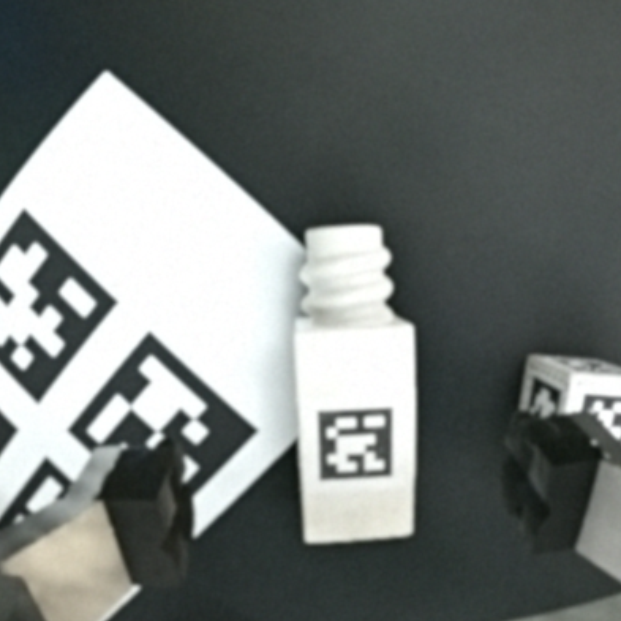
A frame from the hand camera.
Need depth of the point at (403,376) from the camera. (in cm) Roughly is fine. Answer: about 13 centimetres
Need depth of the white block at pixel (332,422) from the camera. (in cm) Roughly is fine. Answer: about 13 centimetres
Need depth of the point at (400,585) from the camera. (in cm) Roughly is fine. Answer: about 17 centimetres
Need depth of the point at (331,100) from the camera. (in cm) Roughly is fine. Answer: about 15 centimetres
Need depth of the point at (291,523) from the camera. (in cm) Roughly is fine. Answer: about 16 centimetres
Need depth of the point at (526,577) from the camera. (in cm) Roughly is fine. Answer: about 17 centimetres
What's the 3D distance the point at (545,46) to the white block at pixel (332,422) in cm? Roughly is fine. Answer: about 14 centimetres
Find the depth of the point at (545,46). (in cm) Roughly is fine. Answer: about 15 centimetres
